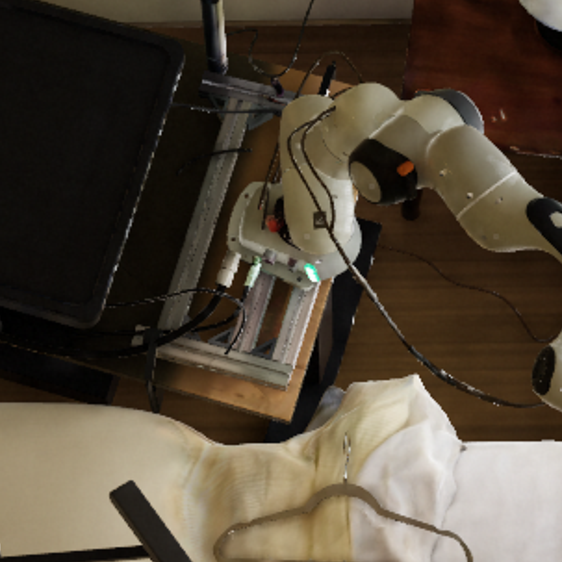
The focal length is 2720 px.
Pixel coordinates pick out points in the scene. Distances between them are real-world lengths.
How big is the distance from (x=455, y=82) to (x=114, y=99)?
789mm

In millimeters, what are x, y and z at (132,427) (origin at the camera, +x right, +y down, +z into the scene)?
(-250, 247, 4573)

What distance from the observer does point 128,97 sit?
14.949 ft

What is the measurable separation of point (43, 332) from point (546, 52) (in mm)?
1128

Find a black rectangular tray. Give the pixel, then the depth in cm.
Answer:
[65, 160], 452.3 cm

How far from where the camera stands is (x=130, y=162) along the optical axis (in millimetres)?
4523

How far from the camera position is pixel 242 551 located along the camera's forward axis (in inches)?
177.50

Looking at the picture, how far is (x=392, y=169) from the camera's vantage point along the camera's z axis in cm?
391.3

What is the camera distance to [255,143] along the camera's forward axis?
4.710 meters

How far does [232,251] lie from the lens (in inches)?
178.86

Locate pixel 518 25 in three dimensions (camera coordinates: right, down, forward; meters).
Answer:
(0.442, -0.476, 5.092)

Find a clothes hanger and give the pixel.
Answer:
[360,490]

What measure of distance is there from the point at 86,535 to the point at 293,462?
0.367 m

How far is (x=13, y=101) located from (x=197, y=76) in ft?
1.186

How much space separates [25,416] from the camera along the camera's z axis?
180.38 inches

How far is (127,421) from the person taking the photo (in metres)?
4.579
